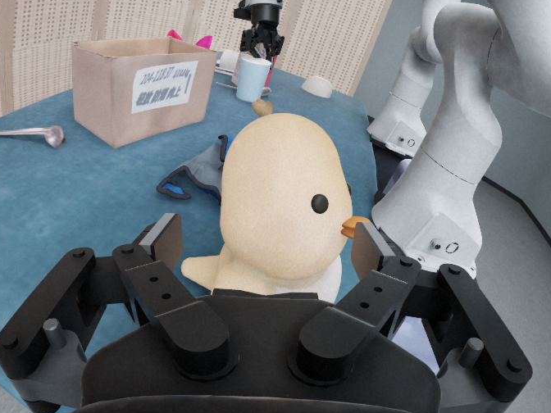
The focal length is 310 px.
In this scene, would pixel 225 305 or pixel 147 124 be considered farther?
pixel 147 124

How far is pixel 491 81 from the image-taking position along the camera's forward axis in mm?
325

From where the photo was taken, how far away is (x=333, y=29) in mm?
1497

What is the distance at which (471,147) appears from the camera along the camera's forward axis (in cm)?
34.7

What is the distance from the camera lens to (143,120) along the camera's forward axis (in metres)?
0.455

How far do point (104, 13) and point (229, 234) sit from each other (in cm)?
147.9

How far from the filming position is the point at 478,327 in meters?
0.068

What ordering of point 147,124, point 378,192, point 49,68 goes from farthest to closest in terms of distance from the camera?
point 49,68, point 378,192, point 147,124

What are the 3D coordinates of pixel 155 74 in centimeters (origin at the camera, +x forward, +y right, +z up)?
(42.0, -18.5, 20.6)

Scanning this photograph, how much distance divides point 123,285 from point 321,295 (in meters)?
0.142

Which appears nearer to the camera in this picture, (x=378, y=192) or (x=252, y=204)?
(x=252, y=204)

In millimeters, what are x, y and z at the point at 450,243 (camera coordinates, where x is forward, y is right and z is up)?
(421, 273, -58)

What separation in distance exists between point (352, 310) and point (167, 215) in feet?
0.320

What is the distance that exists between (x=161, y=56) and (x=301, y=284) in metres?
0.401

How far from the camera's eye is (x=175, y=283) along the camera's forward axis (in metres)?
0.077

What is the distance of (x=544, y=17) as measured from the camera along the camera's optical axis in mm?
199

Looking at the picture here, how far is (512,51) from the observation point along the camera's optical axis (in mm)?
253

